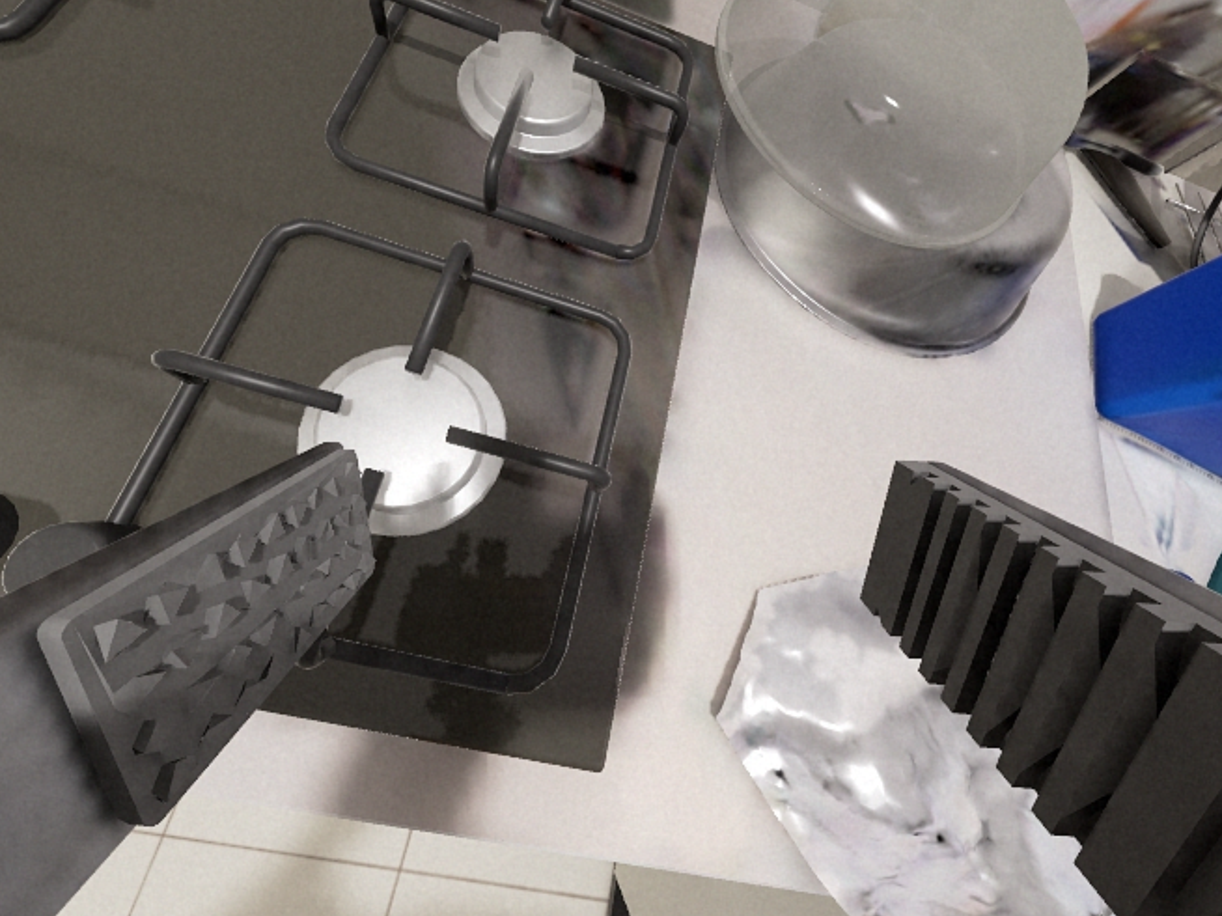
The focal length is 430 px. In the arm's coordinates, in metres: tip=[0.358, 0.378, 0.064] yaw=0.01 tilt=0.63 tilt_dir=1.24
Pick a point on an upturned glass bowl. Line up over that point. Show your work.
Upturned glass bowl: at (916, 81)
Going straight down, the gripper lands at: (536, 540)
Gap right in the image ≈ 0.150 m
Gap up in the image ≈ 0.210 m
Image right, in the arm's axes = (cos(yaw), sin(yaw)) = (cos(0.01), sin(0.01)) = (1.000, 0.010)
Image up, in the arm's axes = (-sin(yaw), cos(yaw)) = (-0.010, 1.000)
Move = gap right · image right + gap up · image up = 0.150 · (1.000, 0.010) + 0.210 · (-0.010, 1.000) = (0.148, 0.211) m
New position = tip + move = (0.358, 0.378) + (0.148, 0.211) = (0.506, 0.589) m
Distance to move = √(0.148² + 0.211²) = 0.258 m
Lined up to begin with (within 0.02 m)? 0.258 ≥ 0.02, so no
